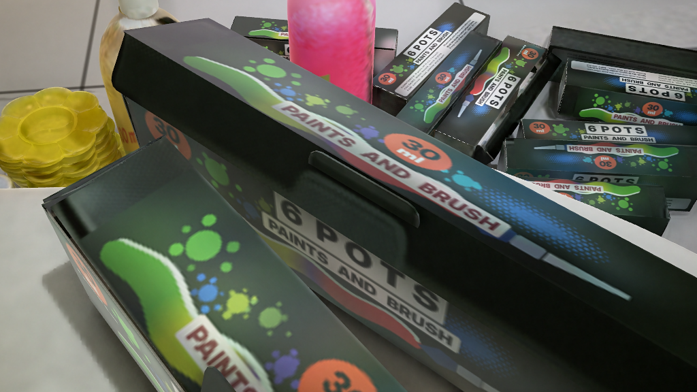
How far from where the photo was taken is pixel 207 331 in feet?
0.489

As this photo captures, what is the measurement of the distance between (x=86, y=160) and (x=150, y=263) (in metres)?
0.400

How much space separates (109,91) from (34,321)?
348 mm

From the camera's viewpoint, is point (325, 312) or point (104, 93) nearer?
point (325, 312)

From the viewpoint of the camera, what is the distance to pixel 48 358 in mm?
190

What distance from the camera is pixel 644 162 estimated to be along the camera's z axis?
1.981 feet

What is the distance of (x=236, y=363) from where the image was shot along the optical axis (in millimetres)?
144

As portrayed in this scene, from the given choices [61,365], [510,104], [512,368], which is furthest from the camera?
[510,104]

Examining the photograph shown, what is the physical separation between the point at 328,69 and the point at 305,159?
1.406ft

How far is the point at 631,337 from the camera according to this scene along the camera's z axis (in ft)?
0.444

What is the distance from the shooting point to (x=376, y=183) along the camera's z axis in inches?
6.13

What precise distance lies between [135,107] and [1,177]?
1.176ft

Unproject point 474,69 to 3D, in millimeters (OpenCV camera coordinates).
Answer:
(115, -115, 683)

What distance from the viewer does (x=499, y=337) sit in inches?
6.21

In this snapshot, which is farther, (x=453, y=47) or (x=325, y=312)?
(x=453, y=47)

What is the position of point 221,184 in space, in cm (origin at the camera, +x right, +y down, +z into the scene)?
(-3.4, -0.3, 19.9)

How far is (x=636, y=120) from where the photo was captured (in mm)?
685
